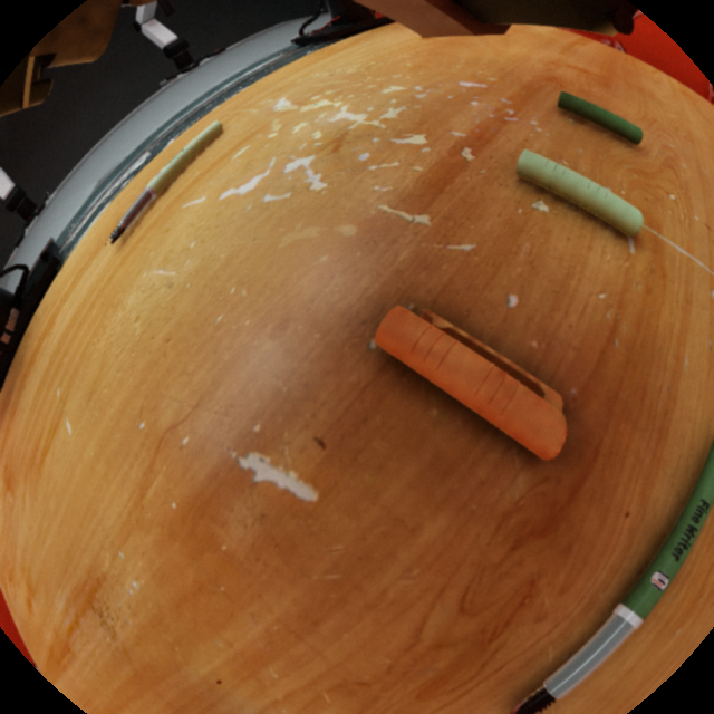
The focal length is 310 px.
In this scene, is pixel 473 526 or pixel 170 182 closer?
pixel 473 526

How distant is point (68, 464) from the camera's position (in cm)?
10.7

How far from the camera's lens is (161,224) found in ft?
0.490

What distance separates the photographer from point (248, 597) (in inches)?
2.88

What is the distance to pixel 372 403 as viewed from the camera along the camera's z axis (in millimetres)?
88

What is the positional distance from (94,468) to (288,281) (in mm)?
128

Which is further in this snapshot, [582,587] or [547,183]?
[547,183]

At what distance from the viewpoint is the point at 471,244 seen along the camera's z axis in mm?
99

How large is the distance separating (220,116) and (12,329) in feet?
0.966

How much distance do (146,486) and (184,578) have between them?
38mm

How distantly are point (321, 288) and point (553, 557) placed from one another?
0.113 m

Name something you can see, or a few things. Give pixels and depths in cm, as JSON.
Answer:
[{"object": "light green pen cap", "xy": [540, 167], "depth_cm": 9.2}, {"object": "orange pen cap", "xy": [475, 376], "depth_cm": 7.1}, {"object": "dark green pen cap", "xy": [590, 113], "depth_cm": 10.5}]

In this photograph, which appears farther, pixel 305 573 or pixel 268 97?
pixel 268 97

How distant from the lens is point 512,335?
0.085 meters

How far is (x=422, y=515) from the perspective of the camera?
7.4cm

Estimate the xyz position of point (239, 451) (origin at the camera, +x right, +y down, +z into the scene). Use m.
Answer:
(-0.038, 0.030, 0.091)

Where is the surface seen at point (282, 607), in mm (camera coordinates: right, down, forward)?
(-23, 76, 71)

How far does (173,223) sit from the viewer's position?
0.145m
